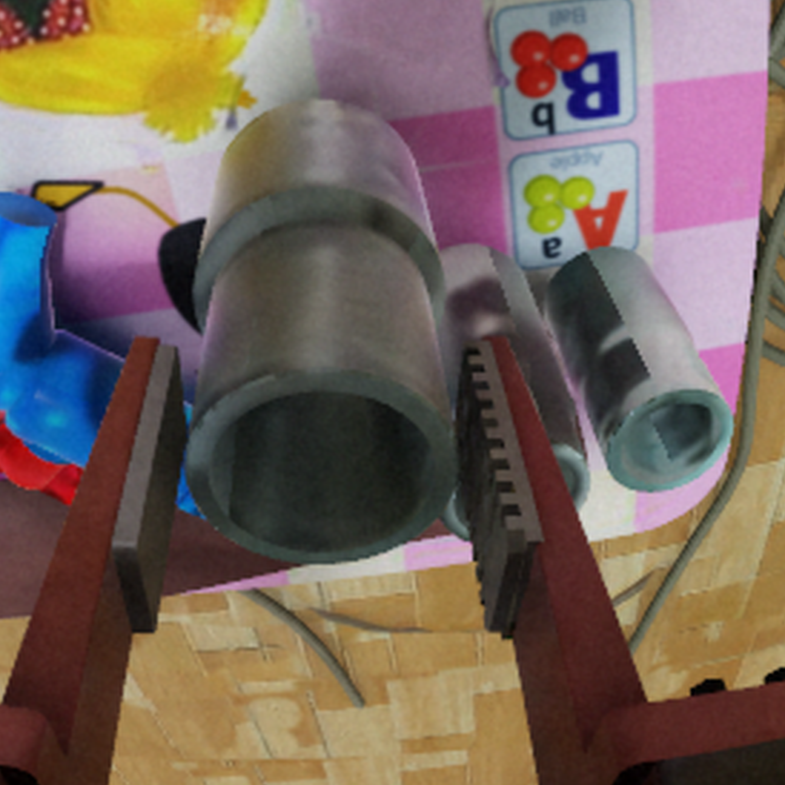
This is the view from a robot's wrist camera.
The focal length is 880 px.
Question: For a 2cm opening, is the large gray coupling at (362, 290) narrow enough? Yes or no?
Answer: no

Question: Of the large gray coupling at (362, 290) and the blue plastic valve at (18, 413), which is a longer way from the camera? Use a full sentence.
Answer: Measured from the camera, the farther of the large gray coupling at (362, 290) and the blue plastic valve at (18, 413) is the blue plastic valve.

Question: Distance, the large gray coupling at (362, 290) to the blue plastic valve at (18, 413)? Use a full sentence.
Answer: Between the large gray coupling at (362, 290) and the blue plastic valve at (18, 413), the distance is 12.6cm.

